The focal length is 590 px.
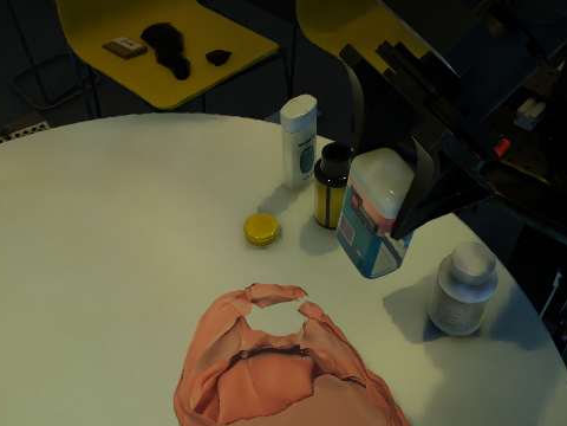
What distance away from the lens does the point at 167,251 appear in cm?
68.8

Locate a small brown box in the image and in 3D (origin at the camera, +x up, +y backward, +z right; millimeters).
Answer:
[126,50], at (432, -1577, -417)

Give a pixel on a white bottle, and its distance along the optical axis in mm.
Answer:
(297,156), 701 mm

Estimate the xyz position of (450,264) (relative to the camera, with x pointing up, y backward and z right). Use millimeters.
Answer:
(-48, -553, 157)

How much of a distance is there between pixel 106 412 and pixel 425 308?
1.104 feet

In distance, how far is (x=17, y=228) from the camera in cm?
71.8

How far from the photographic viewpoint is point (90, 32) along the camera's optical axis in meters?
1.596

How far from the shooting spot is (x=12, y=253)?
693 millimetres

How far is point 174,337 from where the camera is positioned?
61.3cm

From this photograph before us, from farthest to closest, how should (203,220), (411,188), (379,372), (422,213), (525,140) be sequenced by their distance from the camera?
(525,140), (203,220), (379,372), (422,213), (411,188)

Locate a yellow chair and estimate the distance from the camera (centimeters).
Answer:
(79, 81), 203.6 centimeters

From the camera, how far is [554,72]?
2.810ft

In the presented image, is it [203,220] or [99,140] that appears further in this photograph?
[99,140]

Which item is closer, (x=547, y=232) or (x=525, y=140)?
(x=547, y=232)

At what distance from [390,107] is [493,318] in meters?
0.296

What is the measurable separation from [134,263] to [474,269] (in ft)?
1.223

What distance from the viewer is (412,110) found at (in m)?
0.452

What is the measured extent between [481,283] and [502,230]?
1638 mm

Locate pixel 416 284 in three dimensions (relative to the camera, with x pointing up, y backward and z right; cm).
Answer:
(-7.8, -64.5, 14.6)

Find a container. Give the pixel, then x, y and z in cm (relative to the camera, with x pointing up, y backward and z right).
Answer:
(379,185), at (2.0, -42.7, 7.0)

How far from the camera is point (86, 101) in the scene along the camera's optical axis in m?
2.100

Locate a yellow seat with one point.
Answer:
(93, 21)
